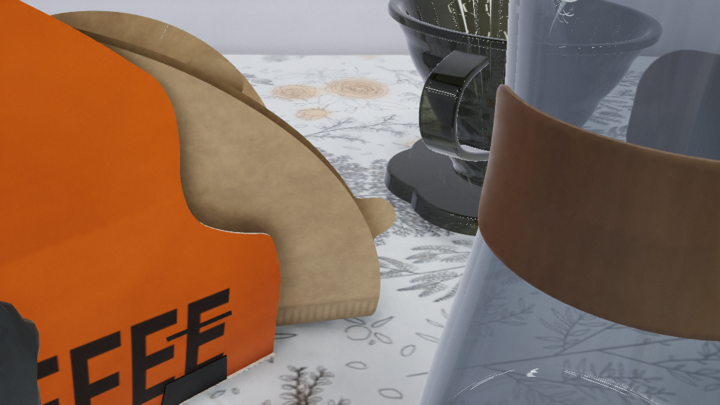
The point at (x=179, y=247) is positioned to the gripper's left.
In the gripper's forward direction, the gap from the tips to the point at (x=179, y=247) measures 82 mm.
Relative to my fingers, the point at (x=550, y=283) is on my right.
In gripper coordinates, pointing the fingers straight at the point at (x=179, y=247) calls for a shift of 48 mm to the left and 25 mm down.
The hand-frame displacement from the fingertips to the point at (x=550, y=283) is 29 mm to the right, 14 mm down and 36 mm forward.
